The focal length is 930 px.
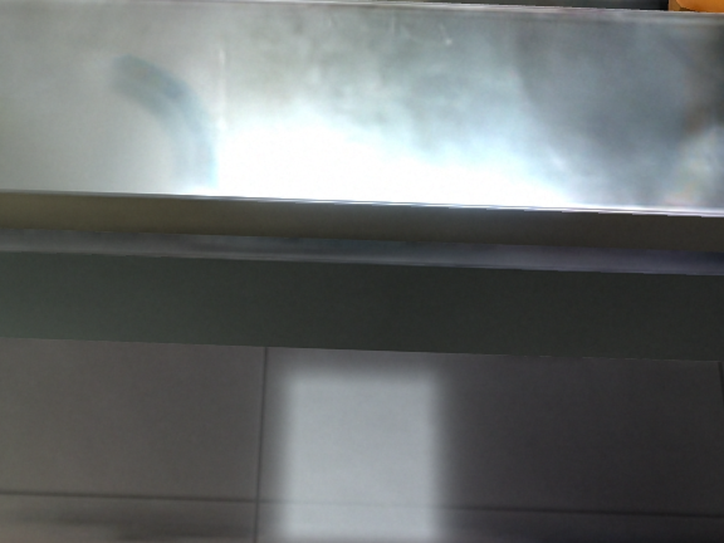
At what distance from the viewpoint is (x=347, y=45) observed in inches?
18.48

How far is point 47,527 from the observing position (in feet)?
3.771

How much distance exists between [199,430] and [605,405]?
533 millimetres

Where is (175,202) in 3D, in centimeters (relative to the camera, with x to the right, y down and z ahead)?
(-8.8, -3.2, 43.7)

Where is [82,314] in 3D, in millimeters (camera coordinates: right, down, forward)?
(-169, 26, 555)

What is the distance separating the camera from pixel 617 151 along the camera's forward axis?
17.83 inches

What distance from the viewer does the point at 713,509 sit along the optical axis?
1.194 meters

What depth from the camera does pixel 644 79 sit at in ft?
1.539

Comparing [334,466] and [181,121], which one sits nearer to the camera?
[181,121]

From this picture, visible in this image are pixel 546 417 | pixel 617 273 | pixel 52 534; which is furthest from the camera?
pixel 546 417

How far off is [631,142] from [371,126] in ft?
0.411

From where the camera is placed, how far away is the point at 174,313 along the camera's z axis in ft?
1.803

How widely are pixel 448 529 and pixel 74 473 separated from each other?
1.569ft

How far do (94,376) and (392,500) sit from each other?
42.4 cm

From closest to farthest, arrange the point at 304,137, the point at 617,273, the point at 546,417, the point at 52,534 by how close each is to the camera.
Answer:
the point at 304,137 < the point at 617,273 < the point at 52,534 < the point at 546,417

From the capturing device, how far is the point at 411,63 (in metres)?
0.467

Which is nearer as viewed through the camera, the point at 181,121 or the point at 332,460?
the point at 181,121

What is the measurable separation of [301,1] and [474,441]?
838 millimetres

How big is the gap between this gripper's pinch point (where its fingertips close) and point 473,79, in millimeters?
405

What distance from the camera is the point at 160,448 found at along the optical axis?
1.194 m

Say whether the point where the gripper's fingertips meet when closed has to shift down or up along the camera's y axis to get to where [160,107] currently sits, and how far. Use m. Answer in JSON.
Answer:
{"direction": "up", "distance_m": 0.086}

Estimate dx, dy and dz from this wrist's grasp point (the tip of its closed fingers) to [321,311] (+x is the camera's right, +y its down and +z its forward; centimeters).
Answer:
(-2.1, 1.7, 46.3)

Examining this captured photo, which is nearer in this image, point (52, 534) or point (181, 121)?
point (181, 121)

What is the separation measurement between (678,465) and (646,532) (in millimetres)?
98

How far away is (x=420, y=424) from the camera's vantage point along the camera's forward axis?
1.220m

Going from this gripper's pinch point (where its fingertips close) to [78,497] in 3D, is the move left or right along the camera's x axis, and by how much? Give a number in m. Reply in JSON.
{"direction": "left", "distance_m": 0.356}

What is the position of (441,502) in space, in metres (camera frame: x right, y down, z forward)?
(0.100, 0.291, 1.183)
